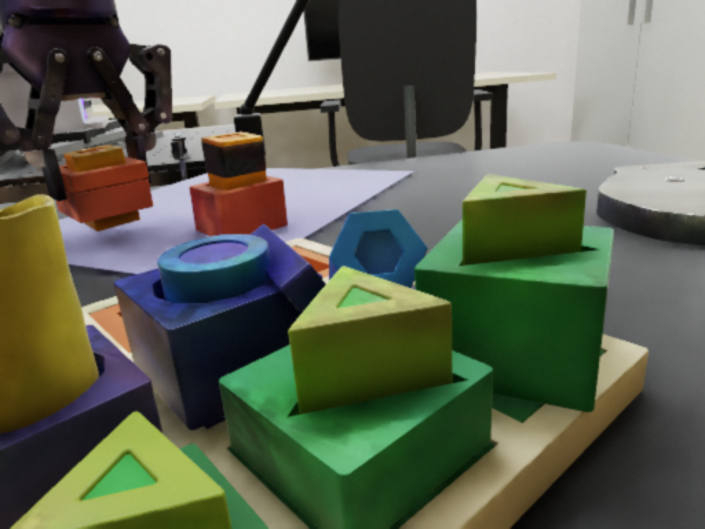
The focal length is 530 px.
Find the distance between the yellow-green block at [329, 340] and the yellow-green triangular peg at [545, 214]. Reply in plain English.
About 8.3 centimeters, straight-line.
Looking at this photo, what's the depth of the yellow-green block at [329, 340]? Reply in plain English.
It's roughly 12.6 centimeters from the lens.
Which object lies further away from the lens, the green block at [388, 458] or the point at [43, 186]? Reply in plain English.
Looks like the point at [43, 186].
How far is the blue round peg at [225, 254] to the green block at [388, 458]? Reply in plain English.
It comes to 9.5 centimeters.
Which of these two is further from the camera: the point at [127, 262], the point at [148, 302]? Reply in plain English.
The point at [127, 262] is further away.
